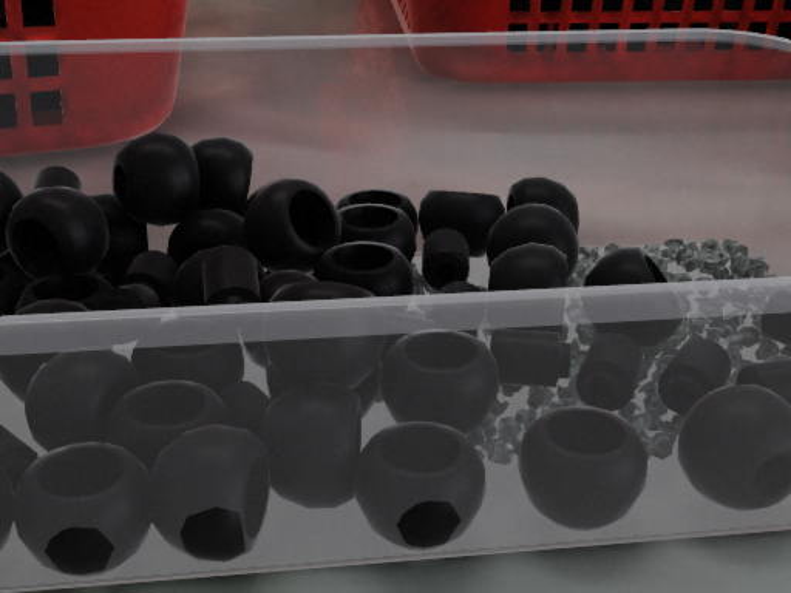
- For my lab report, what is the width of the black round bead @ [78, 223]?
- Somewhere near 1.8 centimeters.
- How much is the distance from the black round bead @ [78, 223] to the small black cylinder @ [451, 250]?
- ~6.7 centimeters
